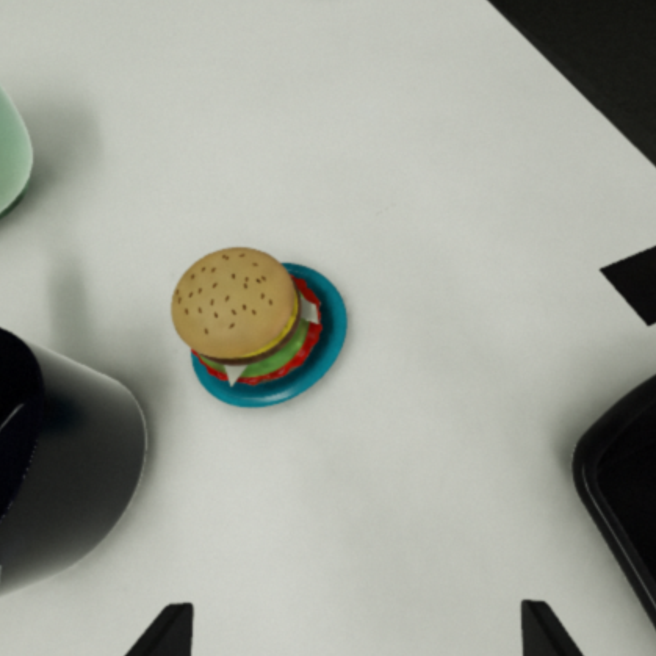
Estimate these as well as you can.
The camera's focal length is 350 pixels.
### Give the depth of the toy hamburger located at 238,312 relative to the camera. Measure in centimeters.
17.3 cm.

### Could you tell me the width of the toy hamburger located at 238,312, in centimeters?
6.6 cm.

